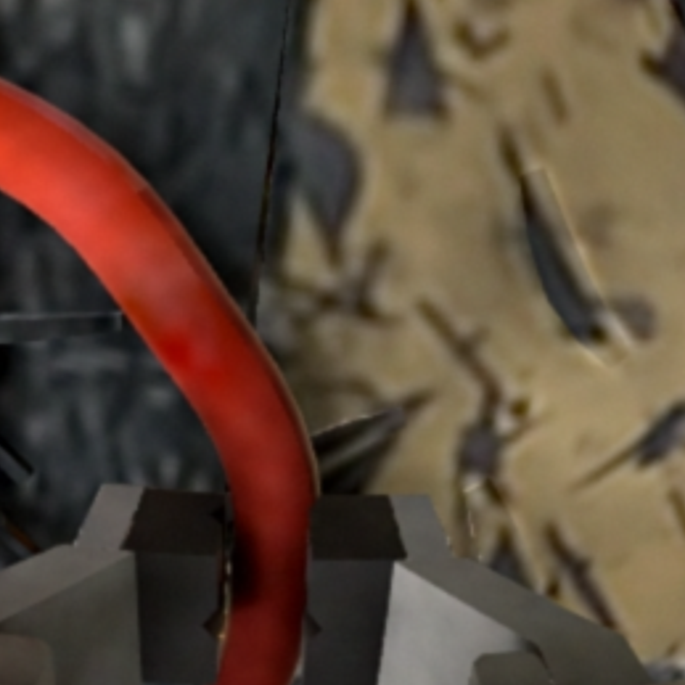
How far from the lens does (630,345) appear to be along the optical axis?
112mm

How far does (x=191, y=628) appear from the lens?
7.5 cm

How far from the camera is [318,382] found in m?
0.109

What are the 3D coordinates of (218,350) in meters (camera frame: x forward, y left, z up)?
(0.078, 0.013, -0.001)

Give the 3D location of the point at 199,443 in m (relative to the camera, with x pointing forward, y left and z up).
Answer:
(0.109, 0.020, -0.015)

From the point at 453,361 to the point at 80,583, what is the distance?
63 millimetres

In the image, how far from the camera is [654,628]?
0.129 m

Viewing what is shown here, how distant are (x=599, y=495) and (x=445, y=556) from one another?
5.5cm

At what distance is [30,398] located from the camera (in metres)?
0.104

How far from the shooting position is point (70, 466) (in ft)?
0.354

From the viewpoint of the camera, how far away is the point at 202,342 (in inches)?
3.04

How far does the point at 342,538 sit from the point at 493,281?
0.046 metres

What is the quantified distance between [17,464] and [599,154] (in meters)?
0.093

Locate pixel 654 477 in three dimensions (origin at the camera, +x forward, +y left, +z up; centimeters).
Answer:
(12.0, -5.2, -2.4)

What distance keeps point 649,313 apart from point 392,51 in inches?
2.18

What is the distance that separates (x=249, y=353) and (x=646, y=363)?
0.218 feet

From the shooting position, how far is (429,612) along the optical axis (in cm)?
7.0

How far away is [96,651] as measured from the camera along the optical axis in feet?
0.224
